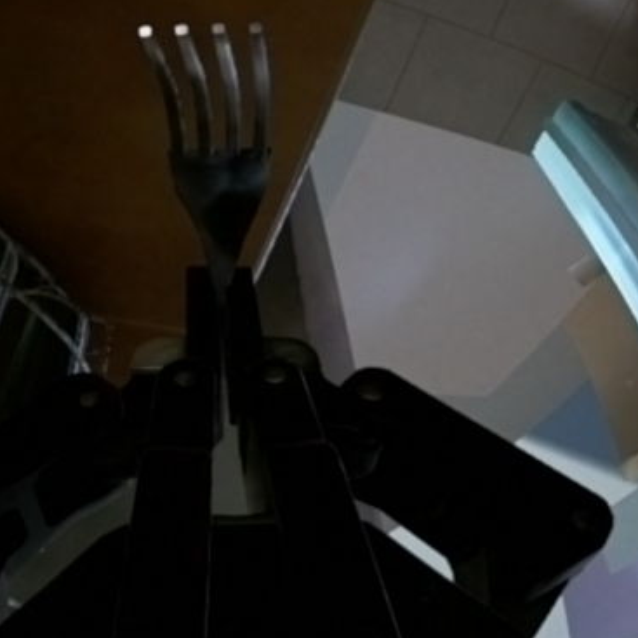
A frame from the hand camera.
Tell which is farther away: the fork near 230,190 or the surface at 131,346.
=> surface at 131,346
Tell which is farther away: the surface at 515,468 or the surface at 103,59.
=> surface at 103,59
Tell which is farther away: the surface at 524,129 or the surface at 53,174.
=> surface at 524,129
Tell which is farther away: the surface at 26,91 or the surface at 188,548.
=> surface at 26,91
